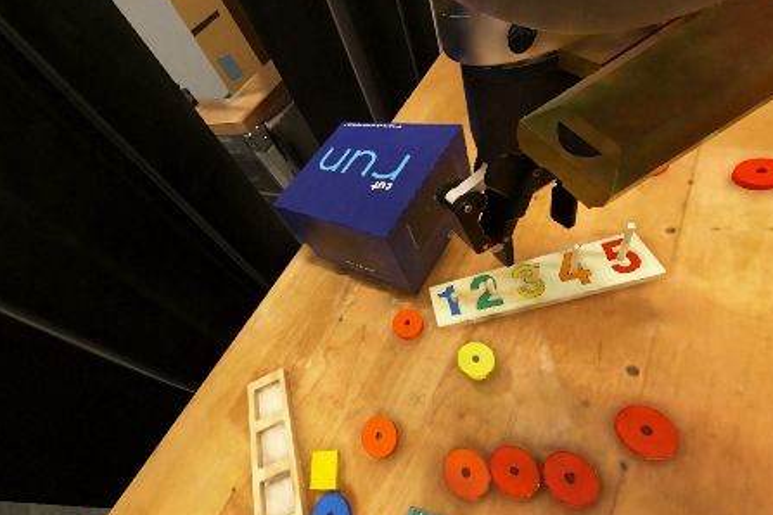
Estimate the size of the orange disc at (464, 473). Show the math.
Real size ≈ 3.7 cm
Opposite edges: (444, 473), (489, 473)
Size in pixels = 489 − 444 = 45 px
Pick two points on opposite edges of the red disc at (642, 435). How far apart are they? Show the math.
Real size ≈ 3.8 cm
Opposite edges: (629, 449), (664, 414)
Size in pixels = √((664 − 629)² + (449 − 414)²) = 49 px
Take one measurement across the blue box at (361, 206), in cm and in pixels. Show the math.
Real size ≈ 19.4 cm
Opposite edges: (333, 253), (414, 122)
Size in pixels = √((414 − 333)² + (253 − 122)²) = 154 px
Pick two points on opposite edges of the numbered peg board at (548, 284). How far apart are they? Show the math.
Real size ≈ 5.5 cm
Opposite edges: (541, 256), (553, 304)
Size in pixels = √((553 − 541)² + (304 − 256)²) = 49 px
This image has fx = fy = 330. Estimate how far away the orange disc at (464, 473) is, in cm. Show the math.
Depth = focal length × real size / size in pixels = 330 × 3.7 / 45 = 27.1 cm
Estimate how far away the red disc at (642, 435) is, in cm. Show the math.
Depth = focal length × real size / size in pixels = 330 × 3.8 / 49 = 25.6 cm
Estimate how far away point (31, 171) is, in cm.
37.3
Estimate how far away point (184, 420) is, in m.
0.45
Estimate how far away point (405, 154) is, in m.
0.39
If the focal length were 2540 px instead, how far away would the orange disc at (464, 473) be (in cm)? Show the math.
Depth = focal length × real size / size in pixels = 2540 × 3.7 / 45 = 208.8 cm
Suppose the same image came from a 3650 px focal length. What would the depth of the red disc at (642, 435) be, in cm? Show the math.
Depth = focal length × real size / size in pixels = 3650 × 3.8 / 49 = 283.1 cm
